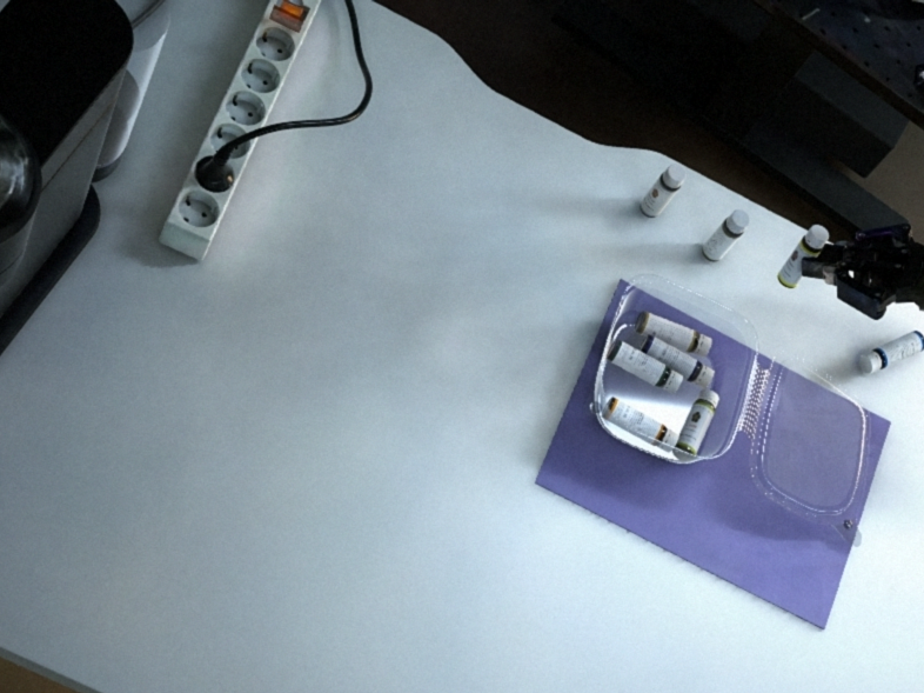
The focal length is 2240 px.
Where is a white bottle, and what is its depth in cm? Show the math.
Pixel: (637, 365)
Endpoints: (610, 348), (667, 379)
Apparent span = sqrt((667 - 610)^2 + (379 - 348)^2) = 65 px
True span ≈ 6.6 cm
Depth = focal length * true span / apparent span = 2240 * 6.6 / 65 = 227.4 cm
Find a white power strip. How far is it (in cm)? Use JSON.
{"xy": [252, 110], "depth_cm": 219.7}
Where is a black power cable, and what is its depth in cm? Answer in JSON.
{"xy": [355, 32], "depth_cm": 227.9}
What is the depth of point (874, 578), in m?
2.297
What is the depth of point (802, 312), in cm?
238.9
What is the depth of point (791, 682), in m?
2.214
